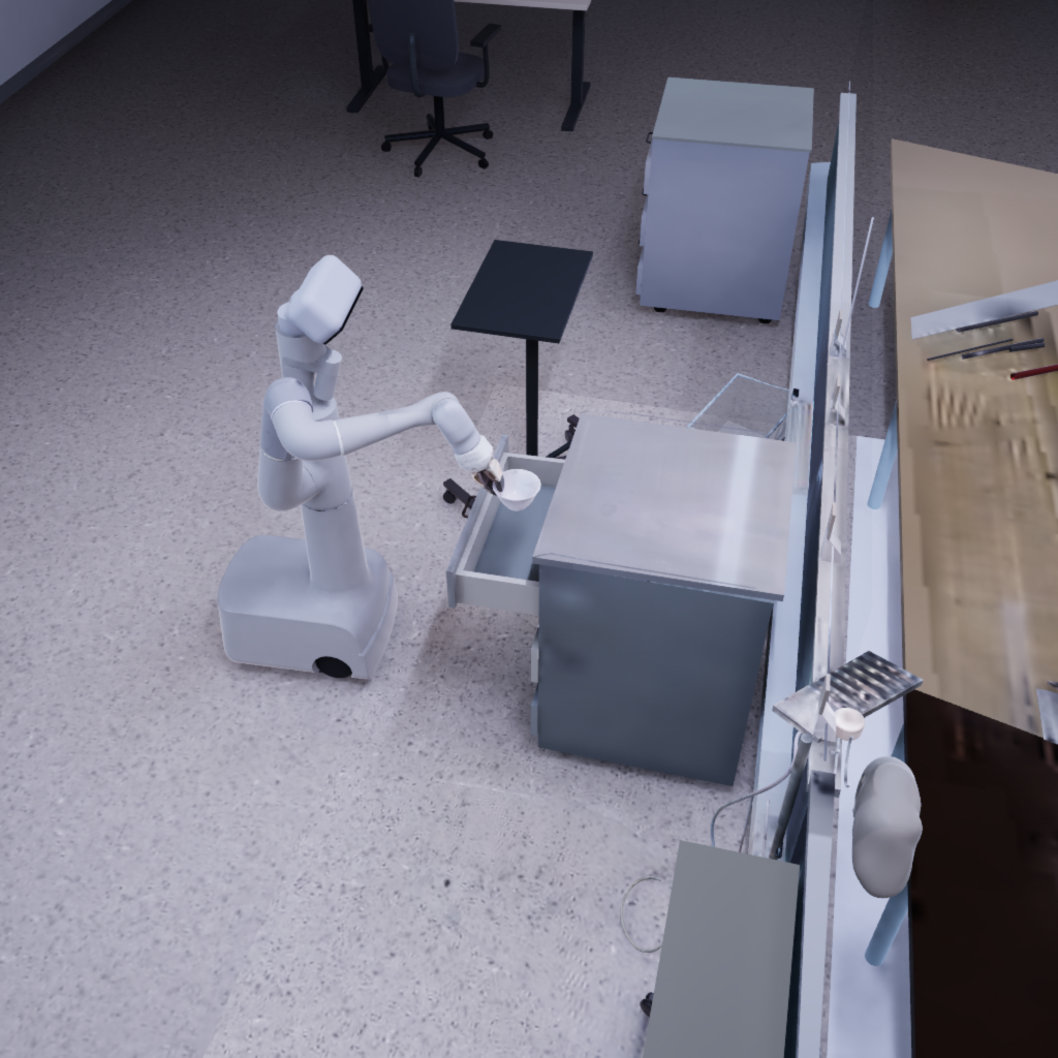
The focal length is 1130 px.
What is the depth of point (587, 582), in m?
2.85
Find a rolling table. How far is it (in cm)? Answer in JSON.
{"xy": [499, 289], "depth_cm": 390.3}
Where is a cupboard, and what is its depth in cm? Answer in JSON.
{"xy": [729, 910], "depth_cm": 223.5}
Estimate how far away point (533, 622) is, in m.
3.83
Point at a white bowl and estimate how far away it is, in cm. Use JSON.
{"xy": [526, 485], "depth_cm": 298.3}
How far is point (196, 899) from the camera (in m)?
3.10
